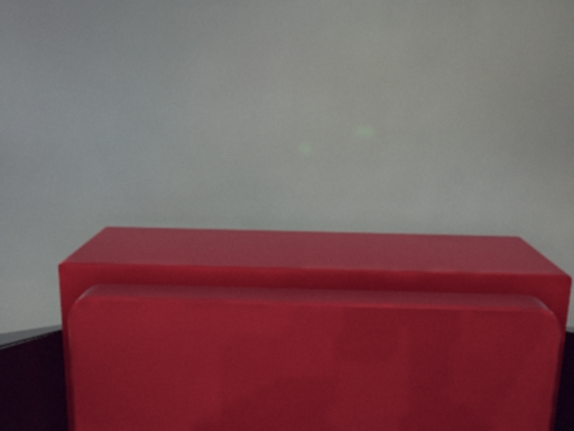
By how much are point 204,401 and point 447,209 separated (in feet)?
0.293

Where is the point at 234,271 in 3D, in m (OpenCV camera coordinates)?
(-0.006, 0.007, 0.079)

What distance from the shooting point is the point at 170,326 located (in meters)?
0.075

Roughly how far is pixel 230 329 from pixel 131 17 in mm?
78

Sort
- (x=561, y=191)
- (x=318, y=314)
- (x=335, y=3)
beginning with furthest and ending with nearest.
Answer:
(x=561, y=191) → (x=335, y=3) → (x=318, y=314)

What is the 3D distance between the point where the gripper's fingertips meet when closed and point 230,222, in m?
0.064

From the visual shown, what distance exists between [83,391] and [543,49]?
0.361 feet

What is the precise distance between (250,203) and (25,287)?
61 mm

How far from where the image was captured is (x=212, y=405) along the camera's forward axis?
7.8 cm

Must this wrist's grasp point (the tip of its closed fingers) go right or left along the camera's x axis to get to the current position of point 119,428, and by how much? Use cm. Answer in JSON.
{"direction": "left", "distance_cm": 2.4}

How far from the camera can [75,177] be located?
14.4 cm

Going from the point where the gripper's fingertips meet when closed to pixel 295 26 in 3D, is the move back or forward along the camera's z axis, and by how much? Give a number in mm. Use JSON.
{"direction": "forward", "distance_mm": 38}

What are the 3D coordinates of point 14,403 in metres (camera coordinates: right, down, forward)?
(-0.030, 0.020, 0.069)

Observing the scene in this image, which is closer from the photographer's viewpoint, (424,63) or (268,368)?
(268,368)

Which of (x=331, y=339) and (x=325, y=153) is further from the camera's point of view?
(x=325, y=153)

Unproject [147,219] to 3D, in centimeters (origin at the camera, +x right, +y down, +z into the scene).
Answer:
(-3.3, 0.1, 14.9)

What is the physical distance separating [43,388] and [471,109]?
0.335 ft

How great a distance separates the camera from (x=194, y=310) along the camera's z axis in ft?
0.246

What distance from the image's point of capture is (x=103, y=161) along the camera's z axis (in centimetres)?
14.2

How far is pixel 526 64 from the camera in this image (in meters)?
0.133

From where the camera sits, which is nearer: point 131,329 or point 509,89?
point 131,329

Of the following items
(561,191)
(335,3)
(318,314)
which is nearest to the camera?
(318,314)

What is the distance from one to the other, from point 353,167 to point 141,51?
52 millimetres

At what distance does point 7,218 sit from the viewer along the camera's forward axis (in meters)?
0.148

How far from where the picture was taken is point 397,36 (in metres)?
0.130

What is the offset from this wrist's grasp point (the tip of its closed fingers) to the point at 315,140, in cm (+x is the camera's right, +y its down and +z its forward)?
(0.3, -3.7, 4.9)

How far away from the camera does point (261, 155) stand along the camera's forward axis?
0.142 metres
